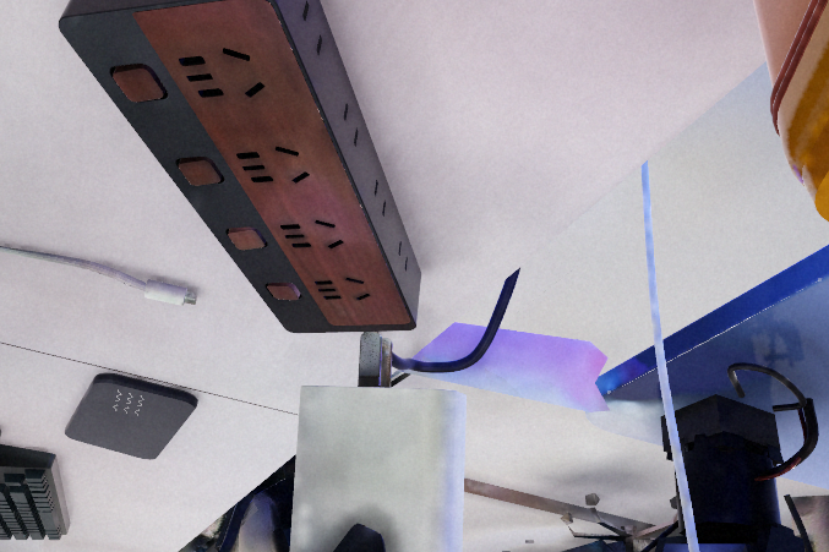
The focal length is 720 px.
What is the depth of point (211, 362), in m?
0.49
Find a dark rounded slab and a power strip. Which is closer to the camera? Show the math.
Dark rounded slab: at (147, 430), depth ~ 59.4 cm
Power strip: at (206, 18), depth ~ 20.3 cm
Compare the depths: 20.3 < 59.4
Closer: power strip
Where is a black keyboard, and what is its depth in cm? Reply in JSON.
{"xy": [34, 492], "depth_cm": 74.4}
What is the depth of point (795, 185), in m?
1.38
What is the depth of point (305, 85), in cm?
22.1
